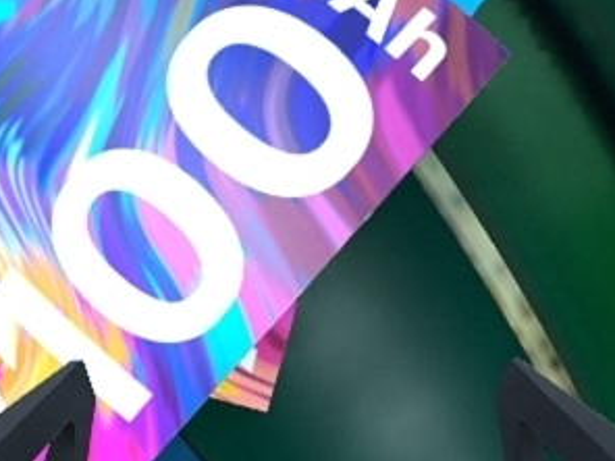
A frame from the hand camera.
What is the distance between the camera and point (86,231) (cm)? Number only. 18.3
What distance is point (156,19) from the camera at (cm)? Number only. 18.1
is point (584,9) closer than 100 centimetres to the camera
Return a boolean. true
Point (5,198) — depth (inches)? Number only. 7.2
